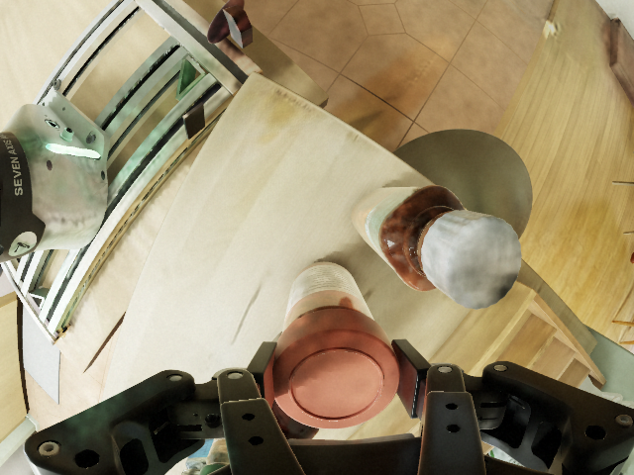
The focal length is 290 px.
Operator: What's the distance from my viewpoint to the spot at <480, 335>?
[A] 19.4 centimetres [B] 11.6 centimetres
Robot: [A] 19.4 centimetres
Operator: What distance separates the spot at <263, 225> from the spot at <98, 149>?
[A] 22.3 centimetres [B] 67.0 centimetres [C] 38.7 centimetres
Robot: [A] 22.3 centimetres
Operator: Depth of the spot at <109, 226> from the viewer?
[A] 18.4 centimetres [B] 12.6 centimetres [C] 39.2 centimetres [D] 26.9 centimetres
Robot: [D] 26.9 centimetres
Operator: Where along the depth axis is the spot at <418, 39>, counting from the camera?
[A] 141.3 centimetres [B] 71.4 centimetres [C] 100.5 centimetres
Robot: [C] 100.5 centimetres
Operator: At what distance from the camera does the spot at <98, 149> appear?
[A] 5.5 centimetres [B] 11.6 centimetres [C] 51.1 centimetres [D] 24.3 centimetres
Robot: [D] 24.3 centimetres
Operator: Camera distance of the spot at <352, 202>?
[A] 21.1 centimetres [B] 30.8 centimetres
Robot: [A] 21.1 centimetres
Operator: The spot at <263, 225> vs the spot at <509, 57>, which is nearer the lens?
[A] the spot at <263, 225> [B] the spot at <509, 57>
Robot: [A] the spot at <263, 225>
